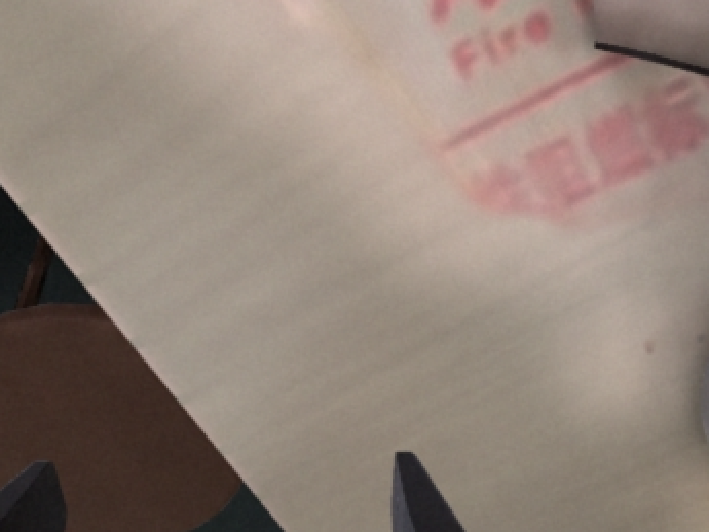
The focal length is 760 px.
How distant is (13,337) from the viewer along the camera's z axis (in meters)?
0.689

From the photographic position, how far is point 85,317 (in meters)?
0.686

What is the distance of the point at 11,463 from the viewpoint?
771mm

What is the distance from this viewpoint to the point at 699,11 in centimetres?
21.6

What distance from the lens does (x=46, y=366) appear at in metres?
0.707
